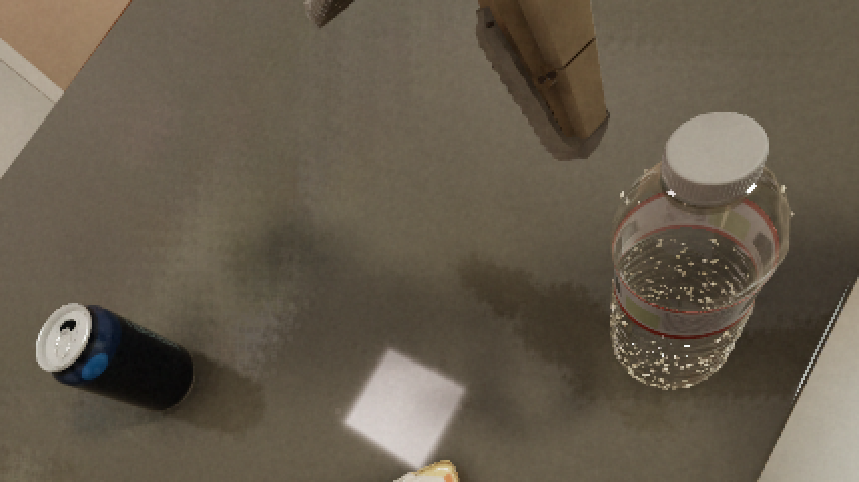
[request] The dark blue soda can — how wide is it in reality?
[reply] 2.5 in
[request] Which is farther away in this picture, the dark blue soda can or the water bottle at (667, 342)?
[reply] the dark blue soda can
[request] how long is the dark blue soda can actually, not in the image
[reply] 5.0 in
